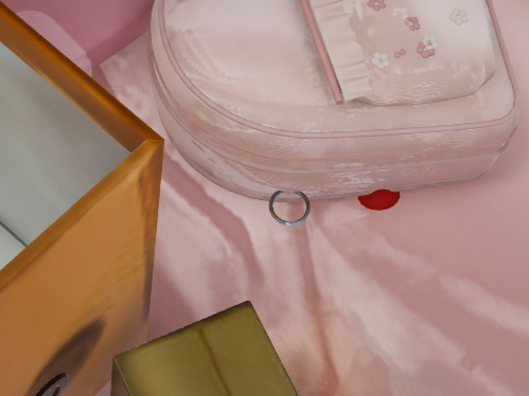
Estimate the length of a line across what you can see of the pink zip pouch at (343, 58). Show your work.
True size ~ 11.1 cm
Edges: (160, 118), (494, 9)
Size in the image = sqrt((494 - 160)**2 + (118 - 9)**2) = 351 px
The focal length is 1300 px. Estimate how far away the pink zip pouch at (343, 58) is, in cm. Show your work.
Depth = focal length * true size / size in the image = 1300 * 11.1 / 351 = 41.1 cm
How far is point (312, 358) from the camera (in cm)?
39.8
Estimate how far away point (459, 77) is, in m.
0.397
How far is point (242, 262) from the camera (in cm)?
41.0
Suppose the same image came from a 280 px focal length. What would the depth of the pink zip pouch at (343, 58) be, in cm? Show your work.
Depth = focal length * true size / size in the image = 280 * 11.1 / 351 = 8.9 cm
